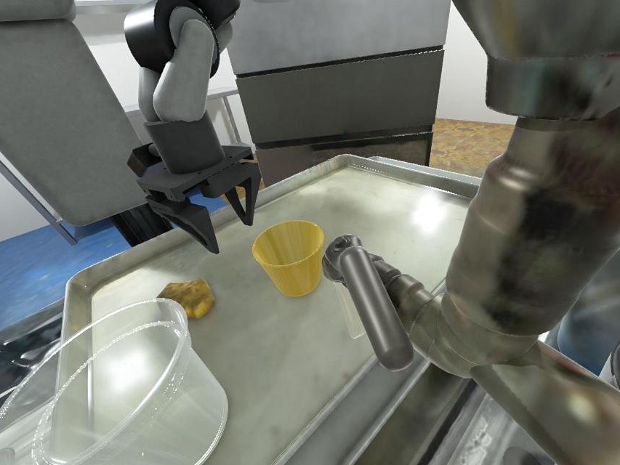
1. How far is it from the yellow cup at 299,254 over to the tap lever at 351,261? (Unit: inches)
10.4 inches
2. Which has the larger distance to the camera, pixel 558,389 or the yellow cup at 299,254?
The yellow cup at 299,254
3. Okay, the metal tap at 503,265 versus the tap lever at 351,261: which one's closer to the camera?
The metal tap
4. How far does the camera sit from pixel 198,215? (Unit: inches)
9.3 inches
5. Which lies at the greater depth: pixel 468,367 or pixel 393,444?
Pixel 393,444
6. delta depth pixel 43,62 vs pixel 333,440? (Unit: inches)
5.5 inches
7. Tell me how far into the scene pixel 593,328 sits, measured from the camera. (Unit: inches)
7.2 inches
